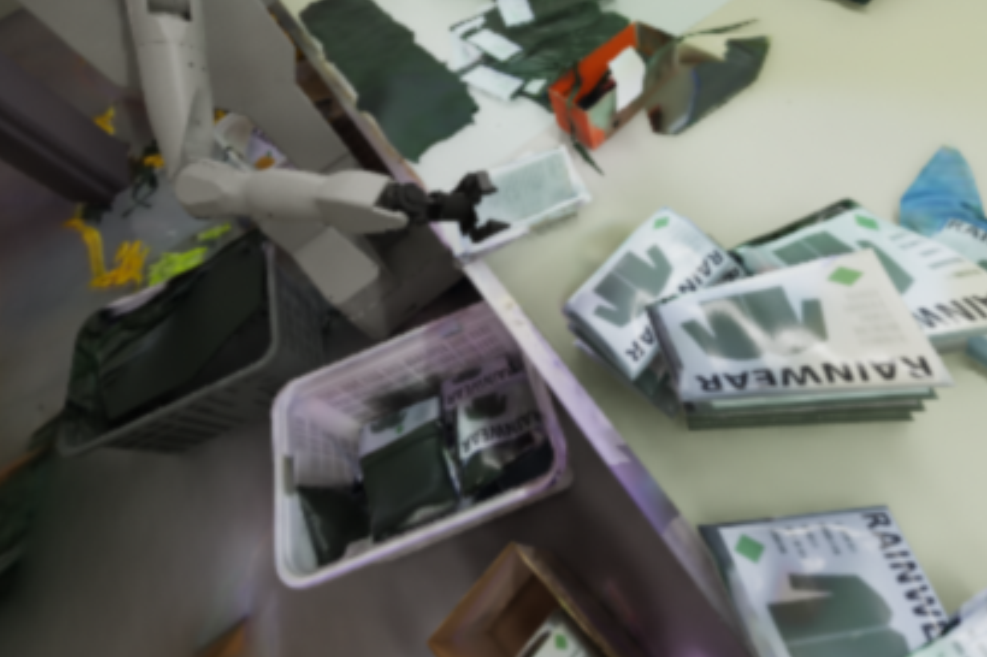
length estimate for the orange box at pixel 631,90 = 34cm
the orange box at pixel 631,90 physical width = 18cm
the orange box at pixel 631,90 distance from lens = 116cm
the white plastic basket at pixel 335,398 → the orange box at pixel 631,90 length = 133cm
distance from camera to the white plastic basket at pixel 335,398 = 171cm
